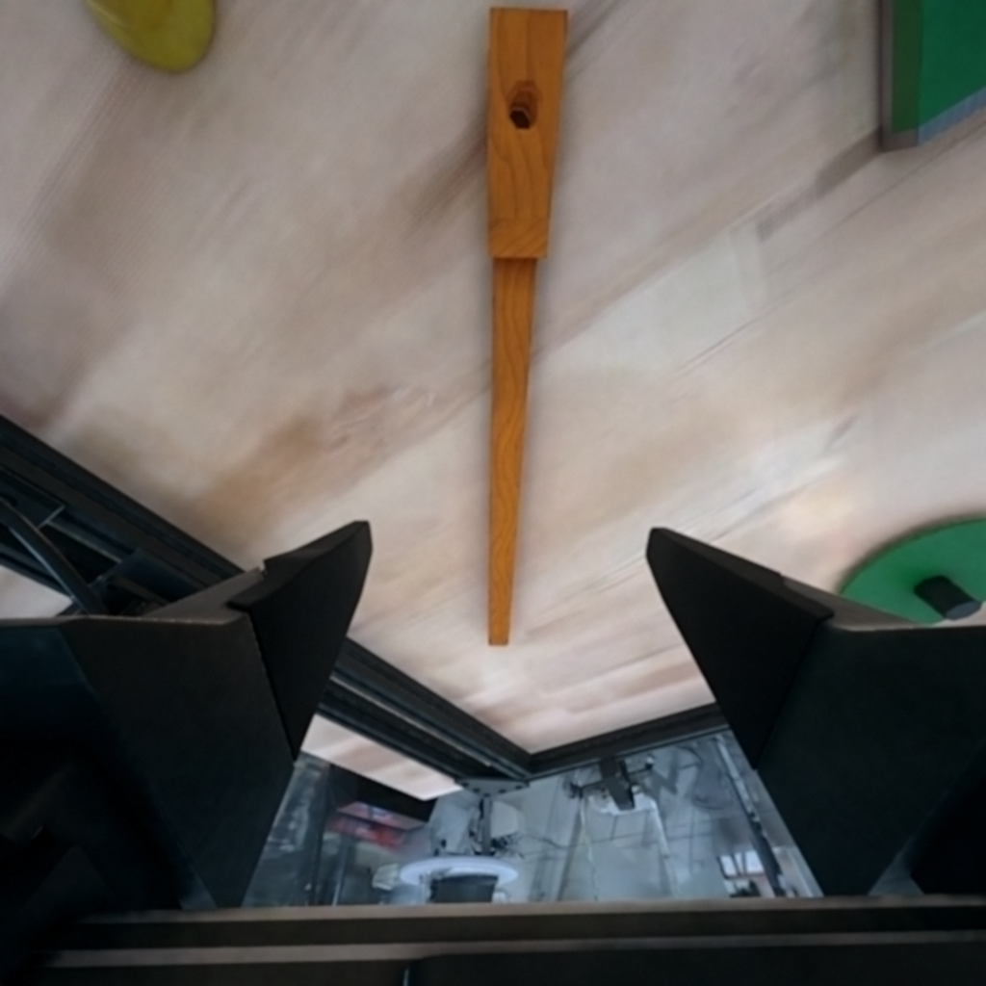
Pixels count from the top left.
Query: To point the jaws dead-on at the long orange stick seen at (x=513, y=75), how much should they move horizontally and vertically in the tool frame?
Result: 0.1 centimeters left, then 11.6 centimeters up
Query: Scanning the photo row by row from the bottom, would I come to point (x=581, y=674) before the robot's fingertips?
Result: yes
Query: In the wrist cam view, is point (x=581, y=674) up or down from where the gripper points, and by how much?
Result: 19.9 centimeters down
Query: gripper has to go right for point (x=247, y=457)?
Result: no
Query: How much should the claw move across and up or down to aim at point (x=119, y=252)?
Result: 14.0 centimeters left, then 8.6 centimeters up
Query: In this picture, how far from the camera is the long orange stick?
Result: about 9.0 centimeters
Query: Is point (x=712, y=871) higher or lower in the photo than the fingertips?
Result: lower
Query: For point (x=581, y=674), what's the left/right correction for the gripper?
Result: 6.8 centimeters right
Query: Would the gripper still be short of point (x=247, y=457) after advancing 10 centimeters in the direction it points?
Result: no
